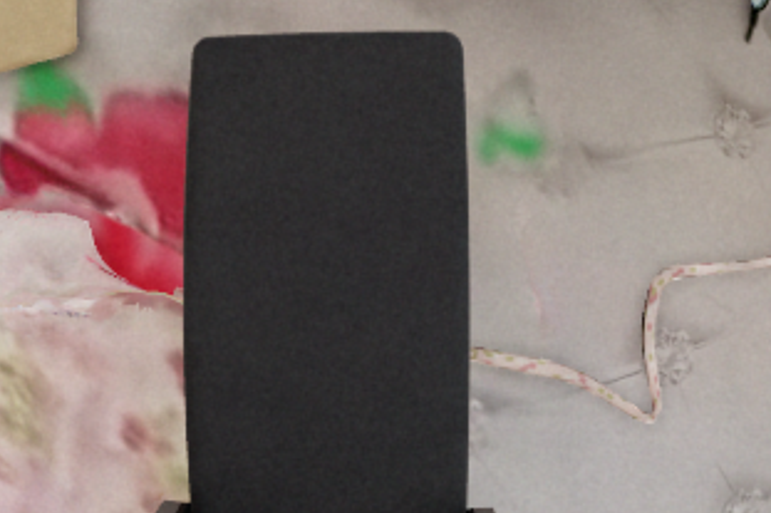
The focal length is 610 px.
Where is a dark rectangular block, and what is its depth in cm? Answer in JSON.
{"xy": [298, 258], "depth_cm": 14.4}
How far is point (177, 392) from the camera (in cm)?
21.0
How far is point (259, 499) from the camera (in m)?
0.14
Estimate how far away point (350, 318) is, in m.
0.14
